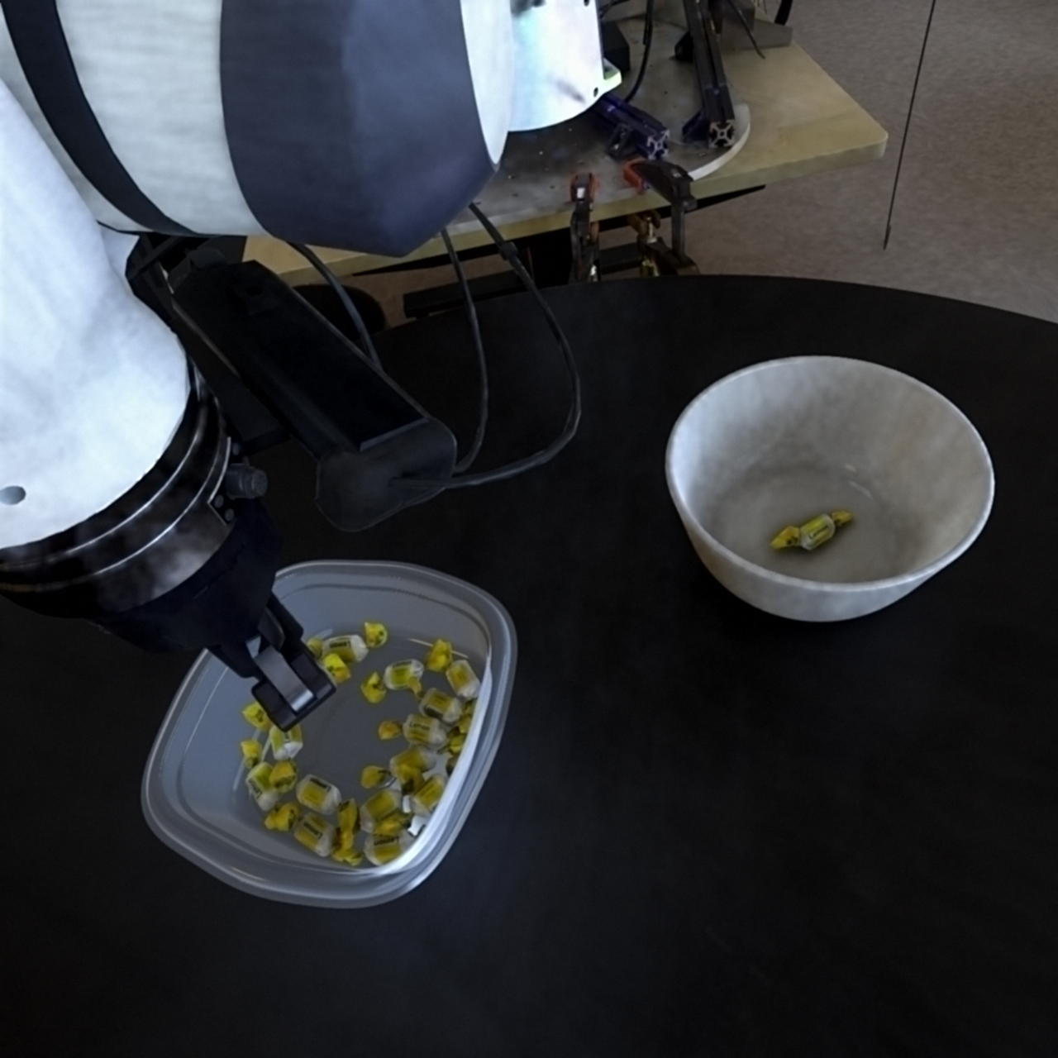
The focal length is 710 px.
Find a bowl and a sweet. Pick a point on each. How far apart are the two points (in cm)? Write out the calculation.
Bowl: pixel (837, 424), depth ~ 43.6 cm
Sweet: pixel (374, 691), depth ~ 40.2 cm
Gap across the image ~ 31.8 cm
Depth gap = 43.6 - 40.2 = 3.4 cm
Straight-line distance = sqrt(gap across the image**2 + depth gap**2) = sqrt(31.8**2 + 3.4**2) = 32.0 cm
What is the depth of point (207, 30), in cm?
14.9
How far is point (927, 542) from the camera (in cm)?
38.7
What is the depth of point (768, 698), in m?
0.379
